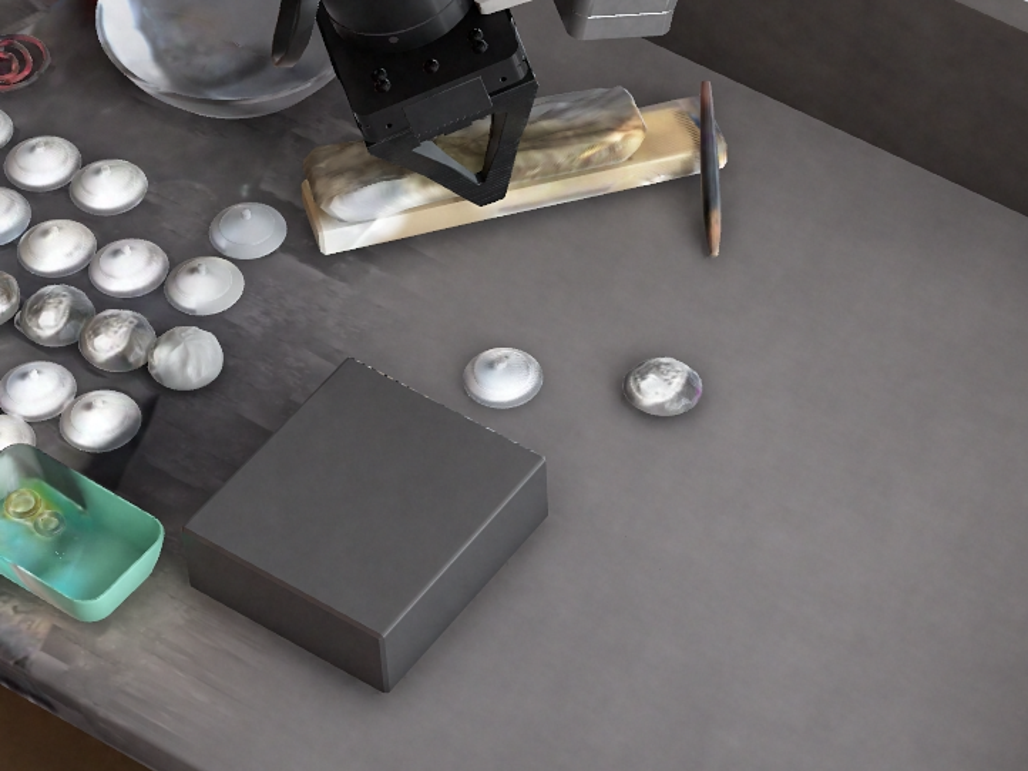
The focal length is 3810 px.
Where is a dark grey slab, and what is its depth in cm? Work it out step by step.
Location: (282, 543)
Edges: (267, 629), (461, 414)
Size in the image = sqrt((461 - 267)**2 + (629 - 414)**2) = 290 px
Real size ~ 10.6 cm
Depth = focal length * real size / size in the image = 3810 * 10.6 / 290 = 139.3 cm
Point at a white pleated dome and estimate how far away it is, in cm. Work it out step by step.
Location: (192, 368)
Edges: (148, 358), (223, 358)
Size in the image = 223 - 148 = 75 px
Real size ~ 2.8 cm
Depth = focal length * real size / size in the image = 3810 * 2.8 / 75 = 142.2 cm
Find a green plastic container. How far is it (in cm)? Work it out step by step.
Location: (101, 530)
Edges: (29, 591), (93, 481)
Size in the image = sqrt((93 - 29)**2 + (591 - 481)**2) = 127 px
Real size ~ 4.7 cm
Depth = focal length * real size / size in the image = 3810 * 4.7 / 127 = 141.0 cm
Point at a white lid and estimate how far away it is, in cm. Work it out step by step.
Location: (184, 290)
Edges: (165, 285), (243, 285)
Size in the image = 243 - 165 = 78 px
Real size ~ 3.0 cm
Depth = focal length * real size / size in the image = 3810 * 3.0 / 78 = 146.5 cm
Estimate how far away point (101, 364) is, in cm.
144.2
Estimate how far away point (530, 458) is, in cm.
137.5
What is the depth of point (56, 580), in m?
1.377
